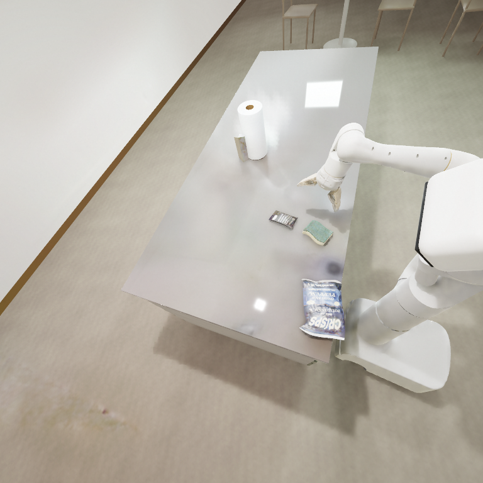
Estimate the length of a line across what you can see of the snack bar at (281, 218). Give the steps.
True size ≈ 11.5 cm
Edges: (272, 215), (294, 223)
Size in the image = sqrt((294 - 272)^2 + (223 - 215)^2) = 23 px
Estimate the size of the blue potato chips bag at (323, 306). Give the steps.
True size ≈ 21.1 cm
Edges: (322, 336), (324, 279)
Size in the image = sqrt((324 - 322)^2 + (336 - 279)^2) = 57 px
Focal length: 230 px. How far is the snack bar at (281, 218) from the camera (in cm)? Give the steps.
Distance from the camera = focal length * true size / size in the image = 230 * 11.5 / 23 = 115.0 cm
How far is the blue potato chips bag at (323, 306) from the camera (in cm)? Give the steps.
Distance from the camera = focal length * true size / size in the image = 230 * 21.1 / 57 = 85.1 cm
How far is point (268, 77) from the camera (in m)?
1.771
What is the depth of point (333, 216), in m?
1.073
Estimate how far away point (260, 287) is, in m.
0.964
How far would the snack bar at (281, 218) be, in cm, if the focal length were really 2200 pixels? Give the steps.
Distance from the camera = focal length * true size / size in the image = 2200 * 11.5 / 23 = 1100.0 cm
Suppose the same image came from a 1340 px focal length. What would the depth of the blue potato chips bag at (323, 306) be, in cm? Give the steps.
Distance from the camera = focal length * true size / size in the image = 1340 * 21.1 / 57 = 496.0 cm
